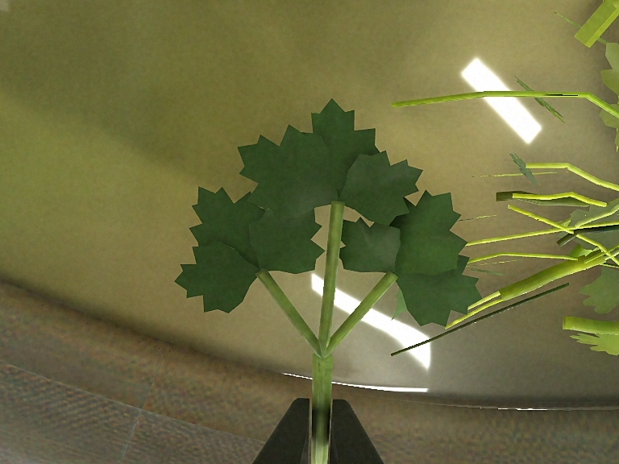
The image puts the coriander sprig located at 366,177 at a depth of 8 centimeters.
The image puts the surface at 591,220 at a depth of 13 centimeters.
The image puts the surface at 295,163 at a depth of 8 centimeters.
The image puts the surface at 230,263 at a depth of 9 centimeters.
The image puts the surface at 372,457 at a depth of 8 centimeters.
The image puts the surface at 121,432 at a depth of 17 centimeters.
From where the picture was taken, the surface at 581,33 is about 11 centimeters away.
